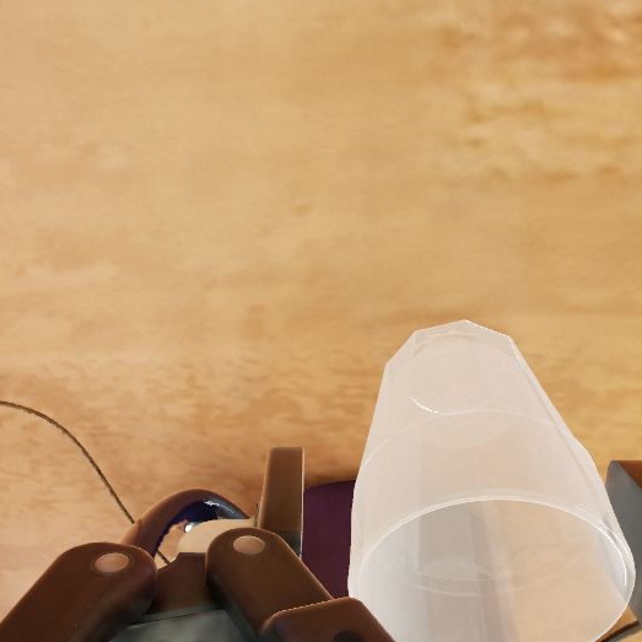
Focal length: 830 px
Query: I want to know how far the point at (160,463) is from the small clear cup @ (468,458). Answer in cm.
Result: About 10.6 cm
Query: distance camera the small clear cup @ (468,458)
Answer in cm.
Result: About 14.4 cm
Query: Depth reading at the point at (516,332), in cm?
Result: About 19.6 cm
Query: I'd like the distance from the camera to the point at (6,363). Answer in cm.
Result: About 20.5 cm
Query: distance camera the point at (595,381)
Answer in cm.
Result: About 20.3 cm
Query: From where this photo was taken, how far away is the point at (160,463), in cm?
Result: About 22.3 cm
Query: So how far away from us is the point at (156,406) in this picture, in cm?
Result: About 21.2 cm
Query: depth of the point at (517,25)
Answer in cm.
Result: About 15.7 cm
